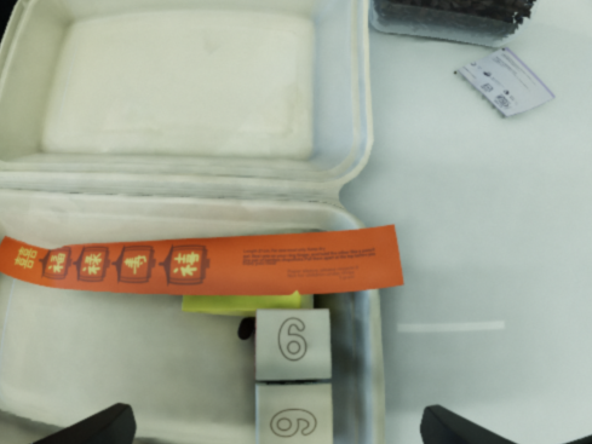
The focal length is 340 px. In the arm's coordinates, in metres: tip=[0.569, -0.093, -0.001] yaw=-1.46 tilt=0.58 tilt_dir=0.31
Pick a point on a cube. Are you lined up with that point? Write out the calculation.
Cube: pixel (277, 414)
Where the gripper would land: (289, 417)
Offset right in the picture ≈ -0.005 m
Offset up in the picture ≈ 0.002 m
Picture right, in the arm's axes = (cos(yaw), sin(yaw)) = (cos(-1.46), sin(-1.46)) = (0.111, -0.994)
Picture up, in the arm's axes = (-sin(yaw), cos(yaw)) = (0.994, 0.111)
Move = offset right × picture right + offset up × picture up = -0.005 × (0.111, -0.994) + 0.002 × (0.994, 0.111) = (0.001, 0.005) m
New position = tip + move = (0.569, -0.093) + (0.001, 0.005) = (0.570, -0.088) m
Distance to move = √(0.001² + 0.005²) = 0.005 m
Lined up (within 0.02 m)? 0.005 < 0.02, so yes
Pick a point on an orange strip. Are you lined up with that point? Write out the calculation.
Orange strip: pixel (128, 271)
Where the gripper would land: (289, 417)
Offset right in the picture ≈ -0.080 m
Offset up in the picture ≈ 0.062 m
Picture right, in the arm's axes = (cos(yaw), sin(yaw)) = (cos(-1.46), sin(-1.46)) = (0.111, -0.994)
Picture up, in the arm's axes = (-sin(yaw), cos(yaw)) = (0.994, 0.111)
Move = offset right × picture right + offset up × picture up = -0.080 × (0.111, -0.994) + 0.062 × (0.994, 0.111) = (0.053, 0.086) m
New position = tip + move = (0.569, -0.093) + (0.053, 0.086) = (0.622, -0.007) m
Distance to move = √(0.053² + 0.086²) = 0.101 m
Lined up (within 0.02 m)? 0.101 ≥ 0.02, so no
